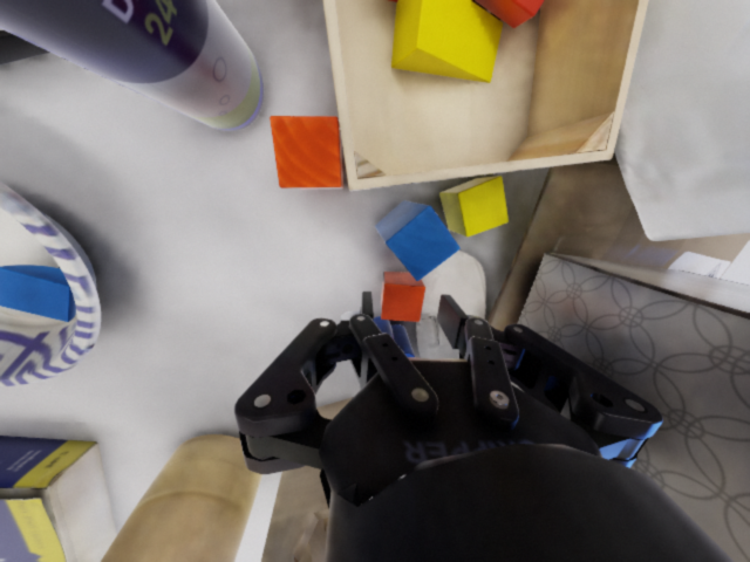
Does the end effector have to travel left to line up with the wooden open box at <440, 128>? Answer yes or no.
no
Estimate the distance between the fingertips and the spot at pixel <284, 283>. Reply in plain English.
My estimate: 0.097 m.
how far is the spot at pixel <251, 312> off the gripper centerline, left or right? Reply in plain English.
Best guess: 0.124 m left.
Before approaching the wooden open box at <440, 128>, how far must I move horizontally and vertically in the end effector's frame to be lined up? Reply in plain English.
It's 0.022 m right and 0.116 m up.
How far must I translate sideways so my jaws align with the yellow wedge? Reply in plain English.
Probably 0.022 m right.
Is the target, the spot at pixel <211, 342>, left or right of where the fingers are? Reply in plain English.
It's left for the spot at pixel <211, 342>.
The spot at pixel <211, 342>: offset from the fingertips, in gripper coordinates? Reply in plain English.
The gripper should go 0.161 m left, 0.044 m down and 0.017 m forward.
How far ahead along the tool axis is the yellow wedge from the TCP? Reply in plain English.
0.011 m.
